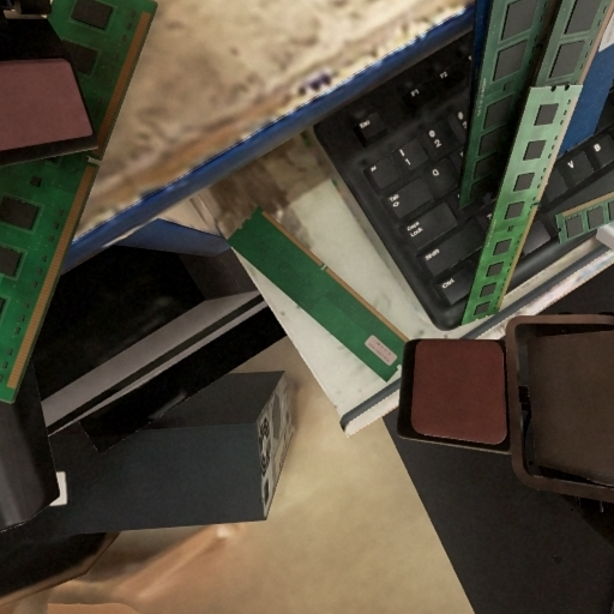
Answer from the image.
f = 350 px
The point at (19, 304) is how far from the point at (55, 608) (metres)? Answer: 1.073
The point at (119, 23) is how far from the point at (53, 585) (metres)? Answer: 0.864
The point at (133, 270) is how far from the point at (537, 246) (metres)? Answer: 0.242
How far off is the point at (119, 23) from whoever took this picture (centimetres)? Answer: 11.1
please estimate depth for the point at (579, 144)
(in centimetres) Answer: 17.4
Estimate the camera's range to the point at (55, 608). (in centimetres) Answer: 90.5
